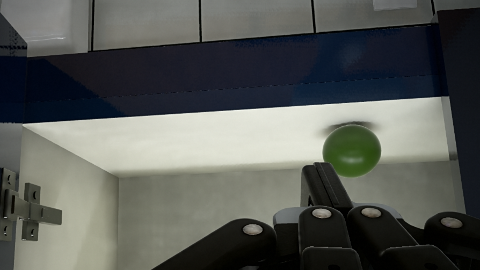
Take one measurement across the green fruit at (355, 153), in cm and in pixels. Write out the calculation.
Actual size ≈ 5.8 cm
Edge pixels: (332, 131), (372, 170)
Apparent size = √((372 − 332)² + (170 − 131)²) = 56 px
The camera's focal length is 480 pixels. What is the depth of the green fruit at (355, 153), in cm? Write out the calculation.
Distance from the camera = focal length × actual size / apparent size = 480 × 5.8 / 56 = 49.7 cm
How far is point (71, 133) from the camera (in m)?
0.53
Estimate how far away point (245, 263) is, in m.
0.11
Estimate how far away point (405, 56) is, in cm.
46.1
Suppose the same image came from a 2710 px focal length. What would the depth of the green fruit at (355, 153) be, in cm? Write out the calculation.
Distance from the camera = focal length × actual size / apparent size = 2710 × 5.8 / 56 = 280.7 cm
